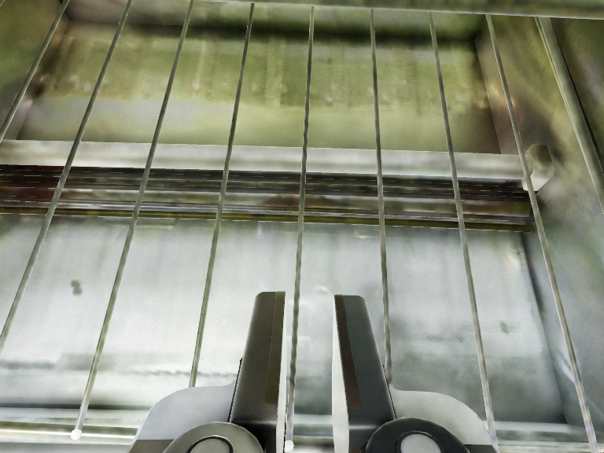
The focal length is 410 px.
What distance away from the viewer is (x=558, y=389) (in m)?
0.160

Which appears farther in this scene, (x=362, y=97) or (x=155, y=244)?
(x=362, y=97)

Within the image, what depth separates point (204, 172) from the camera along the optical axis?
0.177 metres

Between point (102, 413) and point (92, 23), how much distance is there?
0.735 ft

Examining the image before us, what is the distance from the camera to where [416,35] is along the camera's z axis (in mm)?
253

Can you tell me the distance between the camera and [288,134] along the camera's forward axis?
0.215 metres

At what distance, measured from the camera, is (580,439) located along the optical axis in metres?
0.131

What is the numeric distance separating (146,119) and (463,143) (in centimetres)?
16.8

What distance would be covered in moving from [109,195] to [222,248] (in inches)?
2.15

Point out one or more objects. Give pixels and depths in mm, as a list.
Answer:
- toaster oven rack (589, 422): 98 mm

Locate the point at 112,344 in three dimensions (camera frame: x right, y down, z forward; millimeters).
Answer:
(-75, 47, 162)

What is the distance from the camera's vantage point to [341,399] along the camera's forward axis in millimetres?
66

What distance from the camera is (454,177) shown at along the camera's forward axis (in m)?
0.130

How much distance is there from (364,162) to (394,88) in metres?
0.088

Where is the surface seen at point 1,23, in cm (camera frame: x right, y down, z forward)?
(-14.2, -9.6, 19.4)

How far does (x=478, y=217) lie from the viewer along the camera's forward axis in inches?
7.11

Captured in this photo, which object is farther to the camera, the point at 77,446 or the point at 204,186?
the point at 204,186

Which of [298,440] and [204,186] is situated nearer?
[298,440]
